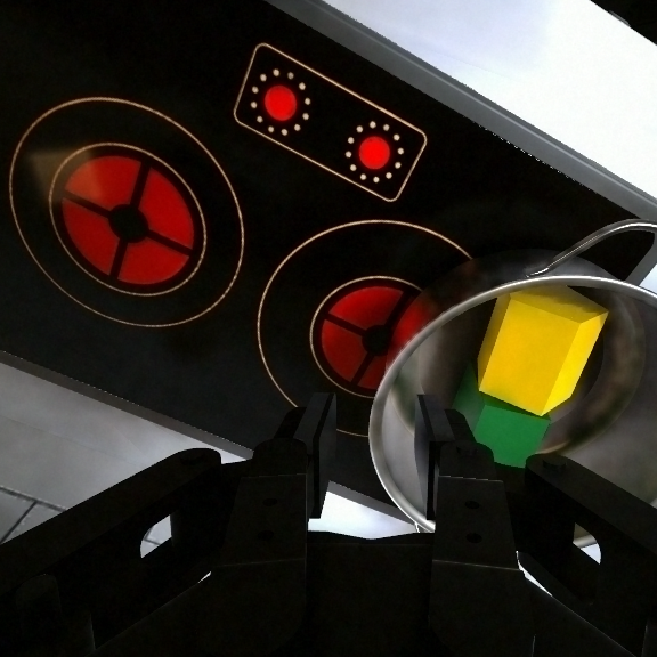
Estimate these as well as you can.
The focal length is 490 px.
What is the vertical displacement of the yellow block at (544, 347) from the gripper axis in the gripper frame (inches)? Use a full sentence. In the tool frame, the up-or-down offset from the tool line to the yellow block at (544, 347) is 0.8 inches up.
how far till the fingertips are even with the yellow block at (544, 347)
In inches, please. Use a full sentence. The forward offset of the yellow block at (544, 347) from the gripper's fingertips along the gripper's pointing direction is 0.9 inches.
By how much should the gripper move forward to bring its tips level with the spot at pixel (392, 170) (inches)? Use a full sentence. The approach depth from the fingertips to the spot at pixel (392, 170) is about 1.9 inches.
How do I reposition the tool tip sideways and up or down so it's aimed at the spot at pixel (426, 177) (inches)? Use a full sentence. Lining up the fingers on the spot at pixel (426, 177) means moving them 0.7 inches to the right and 3.1 inches up.
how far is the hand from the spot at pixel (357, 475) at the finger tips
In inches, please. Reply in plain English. Distance from the fingertips to the spot at pixel (357, 475): 4.2 inches.
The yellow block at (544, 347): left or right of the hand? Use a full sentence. Relative to the end effector, the yellow block at (544, 347) falls on the right.
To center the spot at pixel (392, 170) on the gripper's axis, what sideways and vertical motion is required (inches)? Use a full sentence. To aim the arm at the spot at pixel (392, 170), jog it 0.2 inches to the right and 3.2 inches up.
